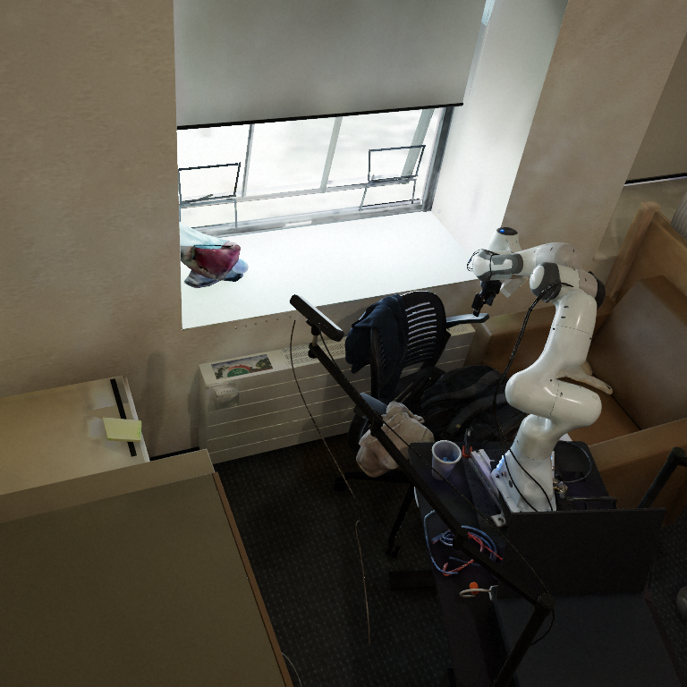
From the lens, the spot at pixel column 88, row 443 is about 7.9 feet away.
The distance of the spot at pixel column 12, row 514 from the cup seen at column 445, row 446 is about 4.0 feet.
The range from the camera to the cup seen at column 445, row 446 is 7.8 feet.
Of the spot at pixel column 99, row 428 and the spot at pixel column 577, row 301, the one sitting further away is the spot at pixel column 99, row 428.
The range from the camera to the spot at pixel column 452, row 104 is 9.8 feet.
